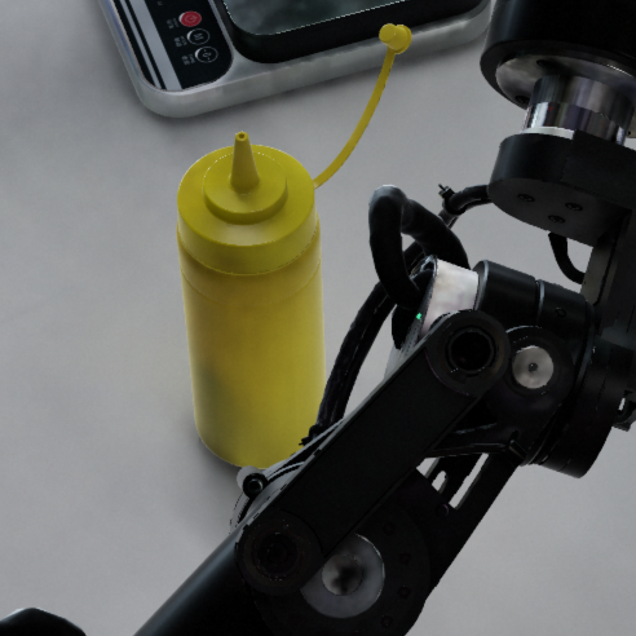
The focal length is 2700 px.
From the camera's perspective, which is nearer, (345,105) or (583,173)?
(583,173)

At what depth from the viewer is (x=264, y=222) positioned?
1175mm

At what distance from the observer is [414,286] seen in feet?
2.833

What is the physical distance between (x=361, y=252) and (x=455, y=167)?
0.250 feet

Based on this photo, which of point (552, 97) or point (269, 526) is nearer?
point (269, 526)

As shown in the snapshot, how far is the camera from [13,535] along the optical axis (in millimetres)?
1277

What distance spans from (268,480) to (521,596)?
373mm

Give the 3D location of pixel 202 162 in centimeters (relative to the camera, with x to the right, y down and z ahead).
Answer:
(-5.1, -6.9, 120.0)

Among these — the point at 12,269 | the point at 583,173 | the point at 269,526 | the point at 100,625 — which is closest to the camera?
the point at 269,526

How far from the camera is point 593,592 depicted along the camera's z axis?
4.099 ft

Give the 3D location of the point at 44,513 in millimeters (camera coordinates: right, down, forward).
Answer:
(-130, 93, 1284)

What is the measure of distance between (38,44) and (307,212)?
35.2 cm

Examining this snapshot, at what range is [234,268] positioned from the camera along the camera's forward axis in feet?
3.870

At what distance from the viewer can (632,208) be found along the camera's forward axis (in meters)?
0.879

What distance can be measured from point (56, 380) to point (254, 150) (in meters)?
0.196

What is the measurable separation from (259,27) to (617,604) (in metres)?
0.380

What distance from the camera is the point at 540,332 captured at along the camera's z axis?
2.770 feet

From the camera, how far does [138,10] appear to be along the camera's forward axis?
1.466 meters

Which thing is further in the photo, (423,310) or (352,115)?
(352,115)

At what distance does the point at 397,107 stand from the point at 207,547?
0.972ft

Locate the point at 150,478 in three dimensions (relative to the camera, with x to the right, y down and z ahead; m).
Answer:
(-0.080, 0.077, 1.296)

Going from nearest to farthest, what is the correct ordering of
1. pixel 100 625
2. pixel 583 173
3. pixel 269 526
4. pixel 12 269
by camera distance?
pixel 269 526 → pixel 583 173 → pixel 100 625 → pixel 12 269

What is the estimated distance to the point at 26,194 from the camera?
1.412m
